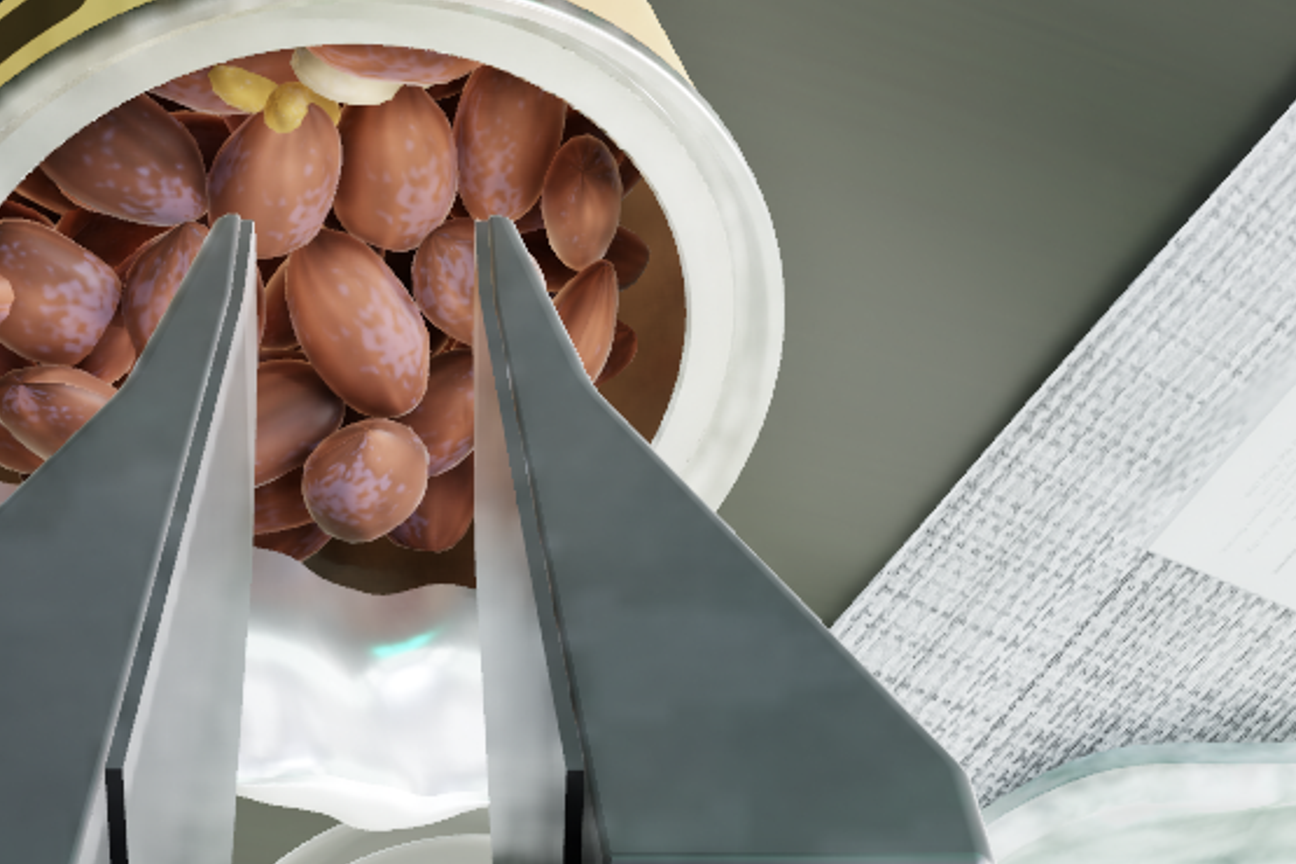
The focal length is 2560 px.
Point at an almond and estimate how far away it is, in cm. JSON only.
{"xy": [288, 164], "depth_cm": 23.5}
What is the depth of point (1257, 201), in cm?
32.1
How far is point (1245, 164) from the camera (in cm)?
31.7
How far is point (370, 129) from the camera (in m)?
0.24
